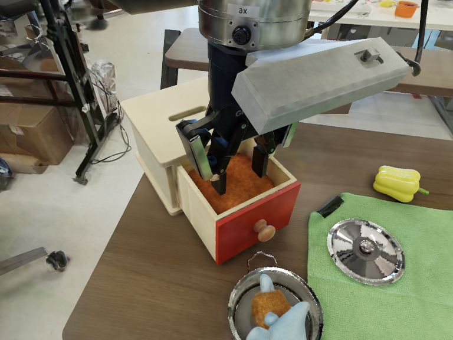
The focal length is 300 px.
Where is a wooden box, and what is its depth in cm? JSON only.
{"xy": [269, 216], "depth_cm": 36.6}
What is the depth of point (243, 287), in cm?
35.0
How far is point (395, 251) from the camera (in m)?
0.399
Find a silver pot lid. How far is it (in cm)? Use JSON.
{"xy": [368, 252], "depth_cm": 39.3}
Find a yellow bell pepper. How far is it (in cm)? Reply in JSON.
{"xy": [387, 183], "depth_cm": 45.3}
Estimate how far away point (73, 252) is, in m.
1.150
